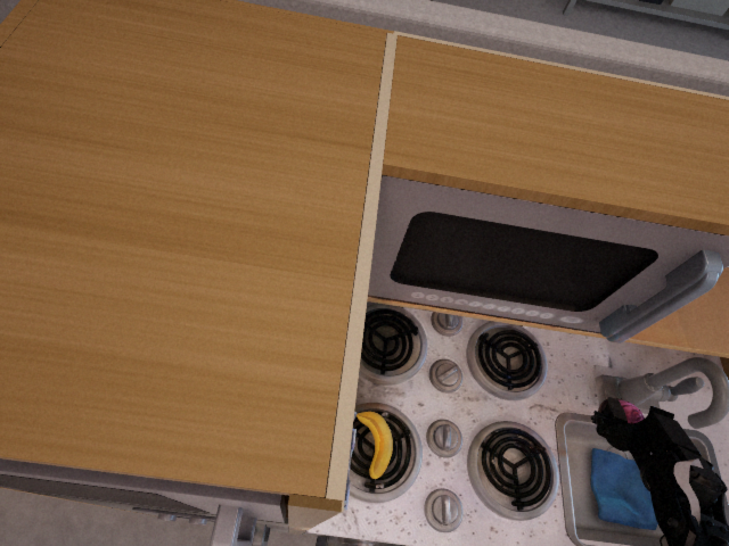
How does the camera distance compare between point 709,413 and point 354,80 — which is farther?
point 709,413

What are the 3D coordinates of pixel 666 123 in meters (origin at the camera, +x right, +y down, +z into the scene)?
(0.262, -0.130, 0.407)

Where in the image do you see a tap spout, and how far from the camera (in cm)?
(718, 386), 58.4 cm

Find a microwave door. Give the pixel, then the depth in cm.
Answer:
(464, 232), 41.3 cm

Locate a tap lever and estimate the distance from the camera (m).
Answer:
[677,390], 0.715 m

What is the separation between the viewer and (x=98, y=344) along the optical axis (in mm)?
247

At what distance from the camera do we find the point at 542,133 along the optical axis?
0.378 m

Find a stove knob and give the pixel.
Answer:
(442, 510)

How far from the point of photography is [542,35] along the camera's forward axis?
50.1cm

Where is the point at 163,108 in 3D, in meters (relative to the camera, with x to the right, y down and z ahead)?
(-0.143, -0.117, 0.335)

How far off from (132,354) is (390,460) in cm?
48.4

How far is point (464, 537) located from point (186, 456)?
53.3cm

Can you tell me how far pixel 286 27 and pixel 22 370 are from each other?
32.3 centimetres

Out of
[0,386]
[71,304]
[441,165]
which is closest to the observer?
[0,386]

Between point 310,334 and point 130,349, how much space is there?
9.5 cm

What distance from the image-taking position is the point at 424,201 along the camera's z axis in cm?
37.2

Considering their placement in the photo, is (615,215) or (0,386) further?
(615,215)

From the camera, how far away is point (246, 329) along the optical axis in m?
0.262

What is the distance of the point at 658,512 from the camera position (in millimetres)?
382

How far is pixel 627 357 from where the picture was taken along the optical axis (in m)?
0.803

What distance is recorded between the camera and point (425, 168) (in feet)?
1.119

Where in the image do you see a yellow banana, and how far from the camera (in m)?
[377, 432], 0.641 m
